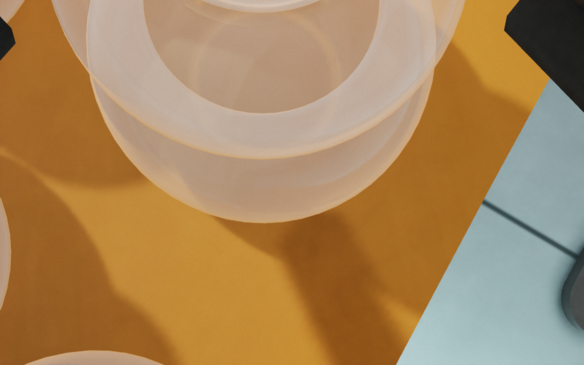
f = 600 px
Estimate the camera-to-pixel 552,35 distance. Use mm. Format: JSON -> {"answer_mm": 98}
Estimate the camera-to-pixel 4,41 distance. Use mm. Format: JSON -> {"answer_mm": 106}
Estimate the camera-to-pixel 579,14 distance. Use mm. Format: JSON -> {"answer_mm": 94}
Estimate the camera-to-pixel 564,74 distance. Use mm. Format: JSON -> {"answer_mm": 92}
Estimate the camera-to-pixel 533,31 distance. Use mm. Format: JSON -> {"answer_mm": 103}
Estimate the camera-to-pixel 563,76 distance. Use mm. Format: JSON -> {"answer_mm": 92}
